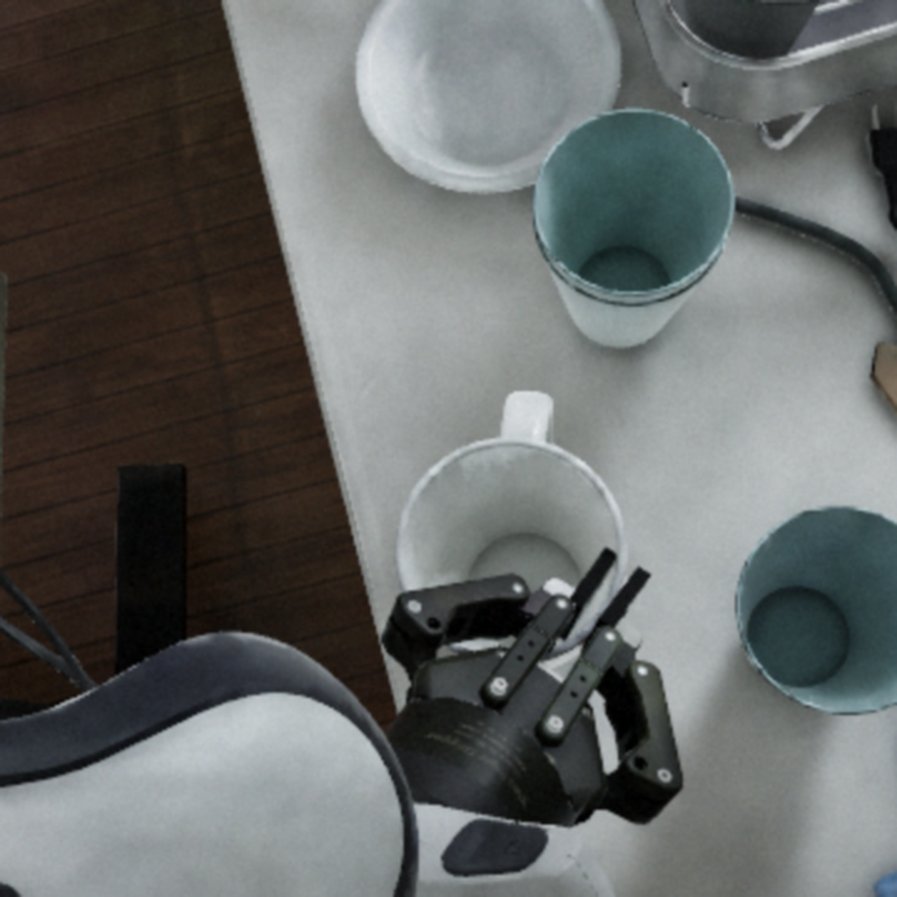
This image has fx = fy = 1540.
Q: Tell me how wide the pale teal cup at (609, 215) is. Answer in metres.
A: 0.089 metres
